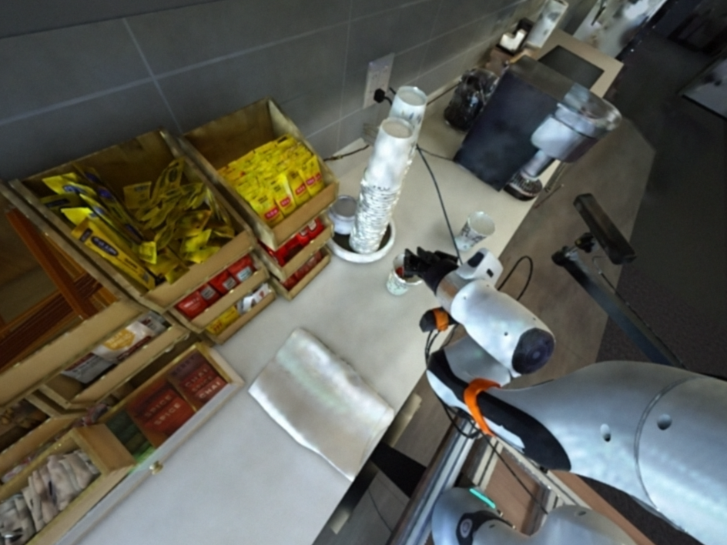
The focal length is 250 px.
> Is the white paper towel near (309, 382) out past 20 cm from the camera? Answer in JSON.
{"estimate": true}
> In the actual world, the white paper towel near (309, 382) is how far from pixel (199, 6)? (in centimetres) Answer in JSON.
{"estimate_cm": 66.1}
> The coffee machine near (529, 108) is how far from the camera? (in centimetres) Answer in JSON.
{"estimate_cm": 76.3}
> 100 cm — is pixel (399, 350) closer than that to the camera? Answer in JSON.
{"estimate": true}
> Taking 60 cm as the threshold, is pixel (32, 380) beyond it from the camera? Answer in JSON.
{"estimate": false}
> Which sits in front relative to the camera, pixel (355, 115) or pixel (12, 259)? Answer in JSON.
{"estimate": "pixel (12, 259)"}
